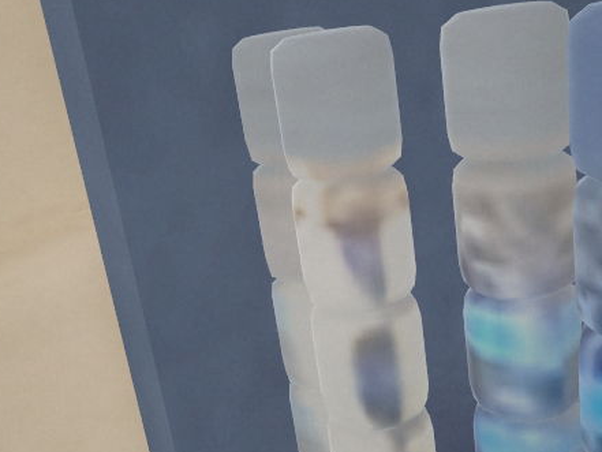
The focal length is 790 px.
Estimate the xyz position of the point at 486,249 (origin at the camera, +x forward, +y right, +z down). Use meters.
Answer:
(0.331, 0.078, 0.010)

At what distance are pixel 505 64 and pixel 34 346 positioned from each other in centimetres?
23.9

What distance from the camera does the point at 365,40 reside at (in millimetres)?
315

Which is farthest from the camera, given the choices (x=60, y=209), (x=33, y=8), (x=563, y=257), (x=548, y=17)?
(x=60, y=209)

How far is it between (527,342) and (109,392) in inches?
8.03

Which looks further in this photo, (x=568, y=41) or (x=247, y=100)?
(x=247, y=100)

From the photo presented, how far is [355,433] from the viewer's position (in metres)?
0.37

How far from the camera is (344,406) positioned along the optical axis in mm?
362

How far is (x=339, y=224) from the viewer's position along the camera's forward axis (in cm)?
33.2

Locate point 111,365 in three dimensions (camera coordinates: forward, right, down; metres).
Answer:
(0.393, -0.095, 0.070)

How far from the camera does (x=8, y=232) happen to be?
15.09 inches

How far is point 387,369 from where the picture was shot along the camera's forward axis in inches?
13.86

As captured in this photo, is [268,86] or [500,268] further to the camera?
[268,86]

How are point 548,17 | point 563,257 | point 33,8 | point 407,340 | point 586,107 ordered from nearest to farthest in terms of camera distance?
1. point 586,107
2. point 548,17
3. point 563,257
4. point 407,340
5. point 33,8

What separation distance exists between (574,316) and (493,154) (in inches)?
3.29

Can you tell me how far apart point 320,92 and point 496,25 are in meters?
0.07

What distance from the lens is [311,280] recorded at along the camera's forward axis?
13.83 inches

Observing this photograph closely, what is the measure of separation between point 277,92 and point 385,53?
47mm

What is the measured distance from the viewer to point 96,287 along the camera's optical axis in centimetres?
38.5

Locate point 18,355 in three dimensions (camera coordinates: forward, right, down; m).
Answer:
(0.355, -0.128, 0.059)

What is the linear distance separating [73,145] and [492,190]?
8.30 inches

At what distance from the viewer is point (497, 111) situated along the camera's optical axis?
30.9 cm

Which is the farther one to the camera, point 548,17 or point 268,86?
point 268,86
